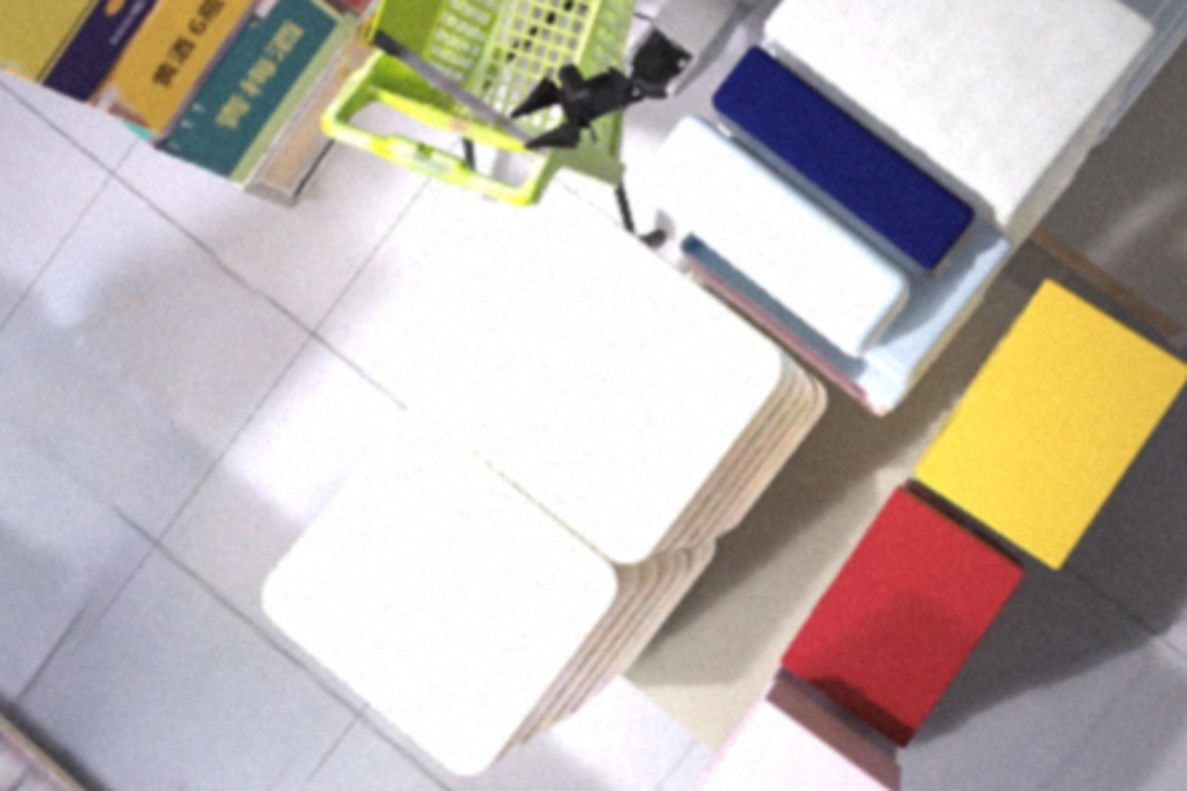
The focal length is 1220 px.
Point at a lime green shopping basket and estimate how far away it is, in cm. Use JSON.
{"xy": [407, 30], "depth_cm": 136.2}
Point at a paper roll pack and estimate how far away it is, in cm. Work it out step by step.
Pixel: (600, 313)
Edge pixels: (483, 291), (724, 475)
Apparent size = √((724 - 483)² + (475 - 291)²) = 303 px
Actual size ≈ 40.7 cm
Depth = focal length · actual size / apparent size = 1220 · 40.7 / 303 = 163.9 cm
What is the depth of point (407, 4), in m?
1.341
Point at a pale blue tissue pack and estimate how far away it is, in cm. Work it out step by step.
Pixel: (816, 260)
Edge pixels: (660, 145), (890, 324)
Apparent size = √((890 - 660)² + (324 - 145)²) = 291 px
Actual size ≈ 36.6 cm
Depth = focal length · actual size / apparent size = 1220 · 36.6 / 291 = 153.4 cm
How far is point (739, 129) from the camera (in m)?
1.581
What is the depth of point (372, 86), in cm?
197.9
